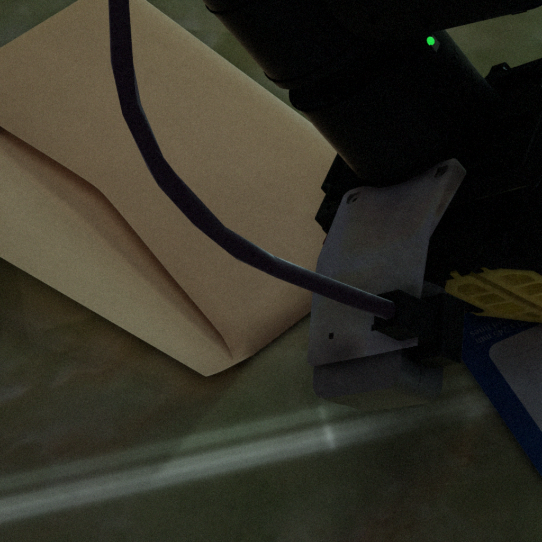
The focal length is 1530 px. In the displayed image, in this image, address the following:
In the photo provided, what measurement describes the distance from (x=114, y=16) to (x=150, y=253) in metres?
0.220

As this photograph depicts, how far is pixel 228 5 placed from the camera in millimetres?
495

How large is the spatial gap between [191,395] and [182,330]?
0.029m

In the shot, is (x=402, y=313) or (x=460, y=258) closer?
(x=402, y=313)

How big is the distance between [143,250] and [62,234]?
3.4cm

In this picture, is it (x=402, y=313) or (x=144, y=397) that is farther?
(x=144, y=397)

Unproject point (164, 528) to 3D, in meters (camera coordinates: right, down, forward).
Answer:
(-0.038, 0.093, 0.552)

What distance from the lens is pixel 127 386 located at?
0.593m

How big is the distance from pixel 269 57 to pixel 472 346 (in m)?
0.151

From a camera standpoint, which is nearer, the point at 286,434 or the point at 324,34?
the point at 324,34

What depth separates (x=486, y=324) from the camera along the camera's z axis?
595 millimetres

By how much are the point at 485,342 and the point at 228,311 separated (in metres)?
0.101

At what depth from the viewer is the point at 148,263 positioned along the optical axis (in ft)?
2.067

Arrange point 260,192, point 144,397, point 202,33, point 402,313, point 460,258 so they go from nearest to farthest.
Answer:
point 402,313, point 460,258, point 144,397, point 260,192, point 202,33

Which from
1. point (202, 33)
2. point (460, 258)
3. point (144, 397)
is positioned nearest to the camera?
point (460, 258)

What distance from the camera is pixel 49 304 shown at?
62.2 cm

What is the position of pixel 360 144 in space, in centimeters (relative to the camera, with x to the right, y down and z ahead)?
(3.1, -4.3, 52.3)

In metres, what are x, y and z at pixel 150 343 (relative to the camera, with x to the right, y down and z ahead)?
(-0.046, 0.028, 0.587)

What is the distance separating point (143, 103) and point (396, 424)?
0.202m

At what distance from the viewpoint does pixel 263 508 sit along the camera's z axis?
1.816ft

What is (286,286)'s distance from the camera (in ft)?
2.005

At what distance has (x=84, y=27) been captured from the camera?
2.360 ft

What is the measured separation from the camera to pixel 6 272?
63.5 centimetres
